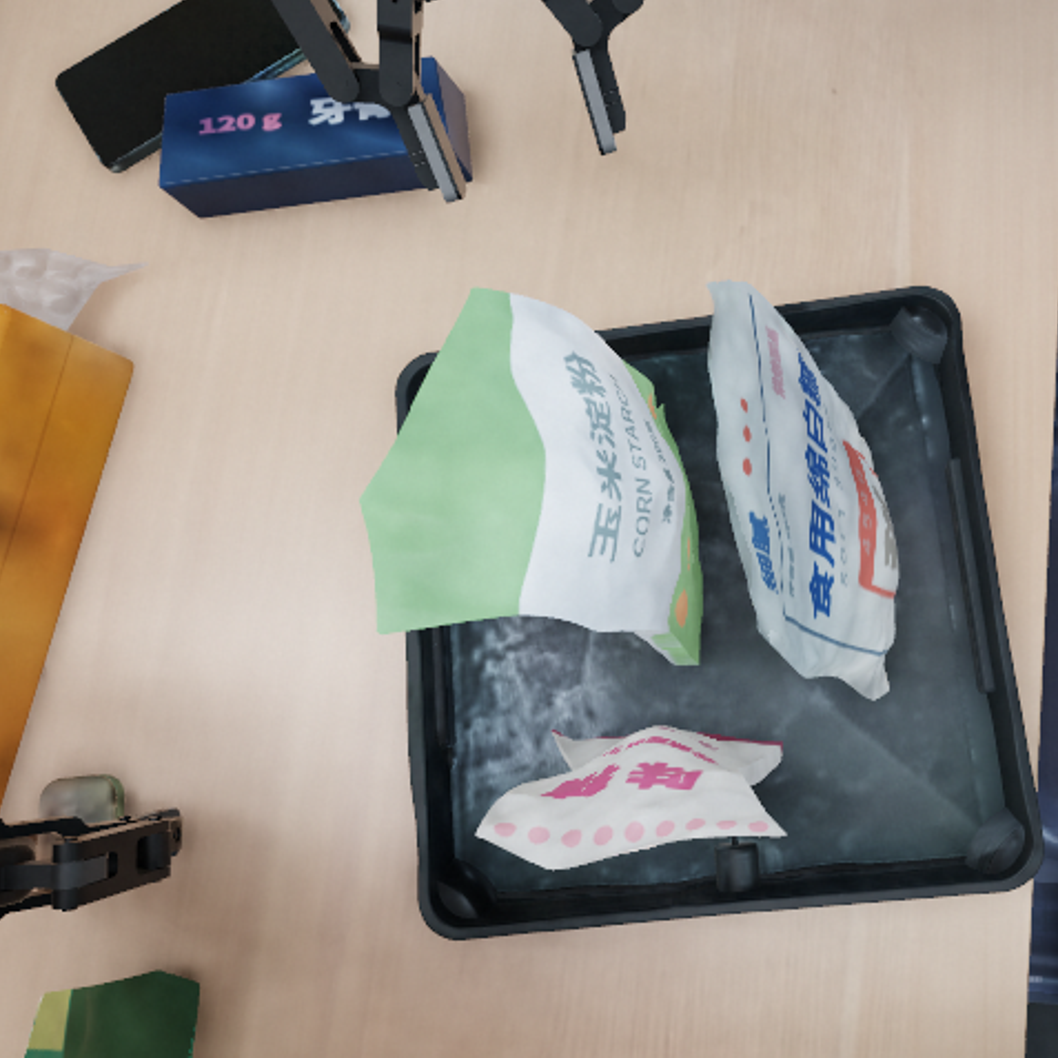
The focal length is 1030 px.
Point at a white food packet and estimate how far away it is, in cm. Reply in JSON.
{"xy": [843, 631], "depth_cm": 42.4}
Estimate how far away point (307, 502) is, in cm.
53.9
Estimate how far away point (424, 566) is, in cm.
36.3
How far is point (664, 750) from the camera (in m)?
0.427
